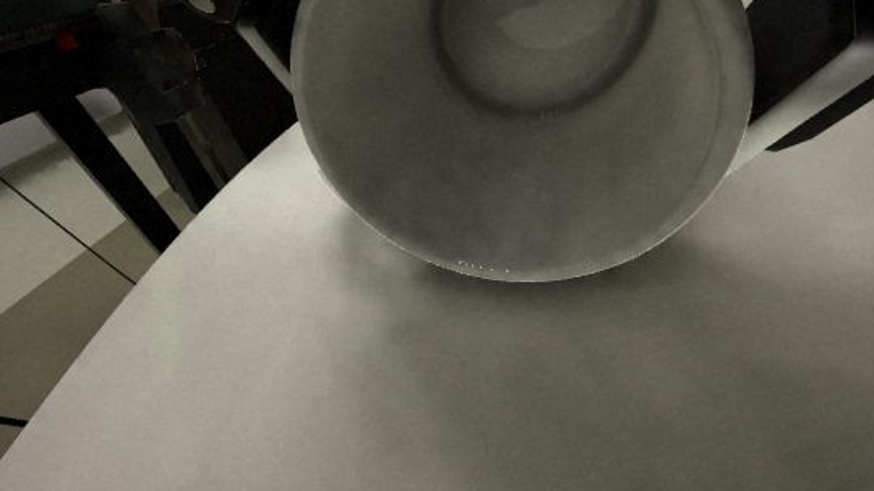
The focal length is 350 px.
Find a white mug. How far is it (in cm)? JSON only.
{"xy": [464, 55], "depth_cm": 14.7}
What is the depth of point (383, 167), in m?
0.107
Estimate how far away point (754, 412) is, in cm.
6.2
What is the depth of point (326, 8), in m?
0.069
